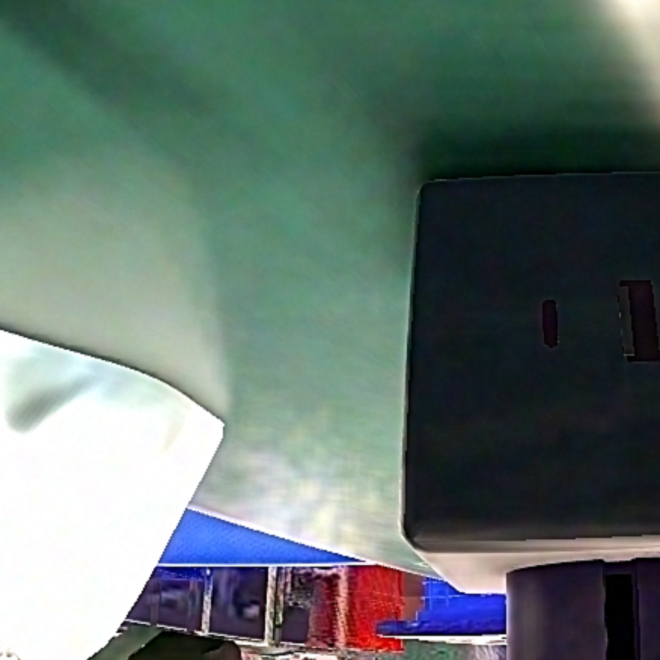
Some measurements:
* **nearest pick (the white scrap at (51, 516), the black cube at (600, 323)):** The black cube.
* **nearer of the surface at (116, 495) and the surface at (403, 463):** The surface at (403, 463).
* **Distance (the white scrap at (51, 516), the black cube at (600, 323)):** 15.1 cm.
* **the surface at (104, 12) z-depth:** 8.9 cm.
